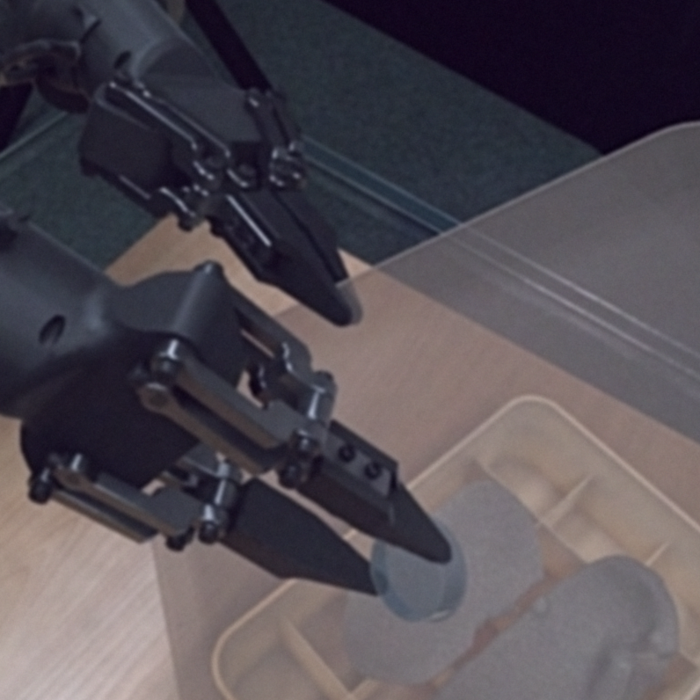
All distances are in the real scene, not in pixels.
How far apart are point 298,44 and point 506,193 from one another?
23.69 inches

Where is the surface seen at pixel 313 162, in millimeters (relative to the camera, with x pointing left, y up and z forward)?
(68, 352, 1701)

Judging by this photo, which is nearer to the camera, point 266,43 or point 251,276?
point 251,276

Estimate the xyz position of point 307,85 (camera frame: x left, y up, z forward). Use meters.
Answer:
(0.090, 0.557, 1.906)

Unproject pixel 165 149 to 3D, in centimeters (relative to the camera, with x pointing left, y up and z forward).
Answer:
(6.7, 7.3, 32.9)

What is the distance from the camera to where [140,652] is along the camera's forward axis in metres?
0.584

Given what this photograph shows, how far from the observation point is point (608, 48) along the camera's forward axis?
1702 mm

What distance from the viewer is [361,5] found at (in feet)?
6.609

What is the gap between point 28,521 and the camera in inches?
24.74

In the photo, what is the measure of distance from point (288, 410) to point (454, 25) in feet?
5.870

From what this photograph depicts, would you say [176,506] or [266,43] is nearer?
[176,506]

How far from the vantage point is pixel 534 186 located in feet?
5.819

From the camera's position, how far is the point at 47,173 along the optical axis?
1.705 metres

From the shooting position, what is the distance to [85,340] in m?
0.235

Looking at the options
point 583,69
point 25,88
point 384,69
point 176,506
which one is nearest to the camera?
point 176,506

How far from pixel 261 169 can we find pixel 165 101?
0.149ft

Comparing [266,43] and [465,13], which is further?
[266,43]

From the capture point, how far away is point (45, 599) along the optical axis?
1.963 ft

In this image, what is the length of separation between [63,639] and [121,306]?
1.369ft

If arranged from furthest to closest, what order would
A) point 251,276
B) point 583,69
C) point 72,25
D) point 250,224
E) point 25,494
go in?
point 583,69 > point 251,276 > point 25,494 > point 72,25 > point 250,224

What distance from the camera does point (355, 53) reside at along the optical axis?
198.1cm

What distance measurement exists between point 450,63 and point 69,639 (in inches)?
64.24
